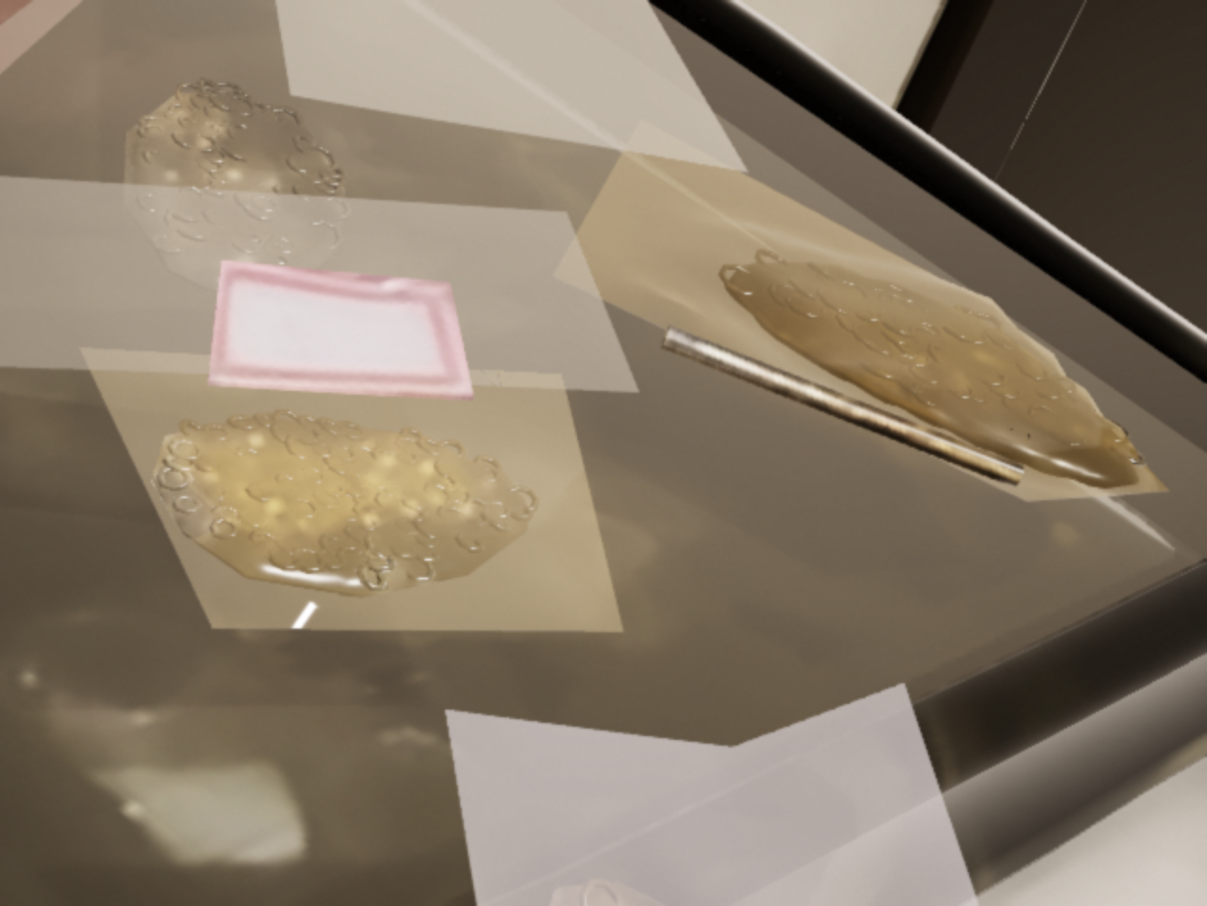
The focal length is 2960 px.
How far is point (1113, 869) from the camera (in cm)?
36.3
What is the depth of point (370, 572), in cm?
29.3
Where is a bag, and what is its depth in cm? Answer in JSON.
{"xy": [744, 304], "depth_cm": 37.7}
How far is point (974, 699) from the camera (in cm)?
32.0
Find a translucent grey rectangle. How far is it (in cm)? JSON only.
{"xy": [12, 253], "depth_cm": 30.9}
